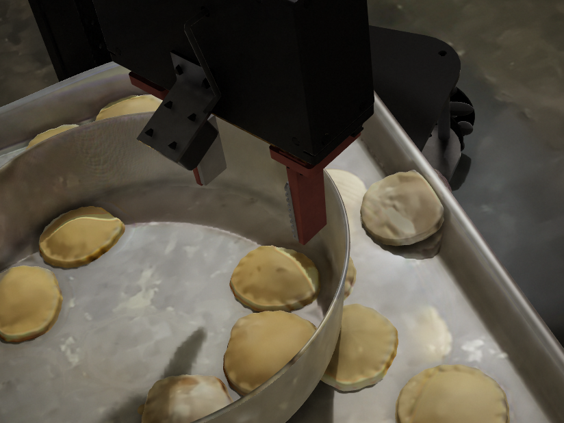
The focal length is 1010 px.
What is the depth value of the pale pastry at x=412, y=200 in cm? Digits only.
63.2
I'm wondering how far the yellow pastry at x=250, y=280 is from the spot at pixel x=244, y=224. Use cm. Digits only.
5.4
Checking: how far is the spot at pixel x=484, y=233 from my camera right now in cm? Digits only.
167.6
How much distance separates the camera from the spot at pixel x=391, y=393 in cm? Digits only.
56.4
